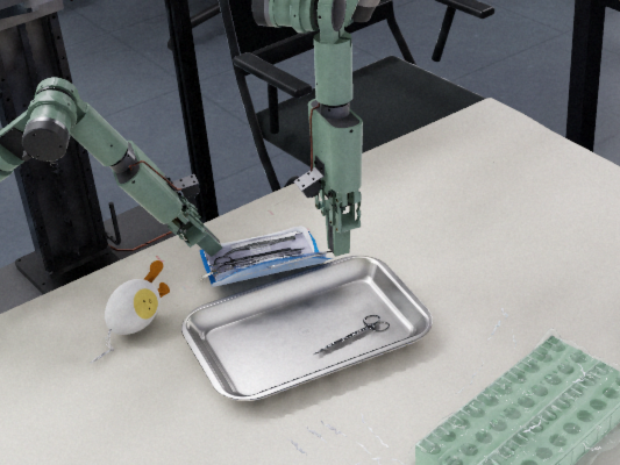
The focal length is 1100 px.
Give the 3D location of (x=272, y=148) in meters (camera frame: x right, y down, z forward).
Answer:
(-0.114, -0.259, 3.387)

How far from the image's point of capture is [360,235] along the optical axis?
65.70 inches

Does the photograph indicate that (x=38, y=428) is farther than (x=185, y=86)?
No

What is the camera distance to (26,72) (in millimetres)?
2024

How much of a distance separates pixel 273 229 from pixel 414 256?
0.749 ft

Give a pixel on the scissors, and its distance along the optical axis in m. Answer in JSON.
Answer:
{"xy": [350, 336], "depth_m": 1.465}

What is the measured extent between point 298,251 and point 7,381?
45.7 centimetres

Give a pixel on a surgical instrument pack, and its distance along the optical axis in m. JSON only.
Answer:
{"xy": [308, 247], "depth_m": 1.650}

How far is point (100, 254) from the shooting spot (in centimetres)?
225.3

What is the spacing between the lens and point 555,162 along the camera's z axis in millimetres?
1800

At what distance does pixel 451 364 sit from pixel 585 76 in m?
1.338

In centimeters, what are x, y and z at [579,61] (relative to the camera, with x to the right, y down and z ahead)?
(62.4, -39.7, 255.2)

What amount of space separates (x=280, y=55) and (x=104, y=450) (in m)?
1.392

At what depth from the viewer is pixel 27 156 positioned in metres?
1.396

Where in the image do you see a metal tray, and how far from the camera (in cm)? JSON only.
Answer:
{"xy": [270, 334], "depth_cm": 149.0}

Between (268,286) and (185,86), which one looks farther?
(185,86)

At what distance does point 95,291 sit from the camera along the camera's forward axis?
1.601 meters

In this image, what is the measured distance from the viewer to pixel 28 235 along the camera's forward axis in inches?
121.53

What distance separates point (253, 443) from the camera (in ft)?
4.352

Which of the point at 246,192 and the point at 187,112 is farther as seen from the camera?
the point at 246,192
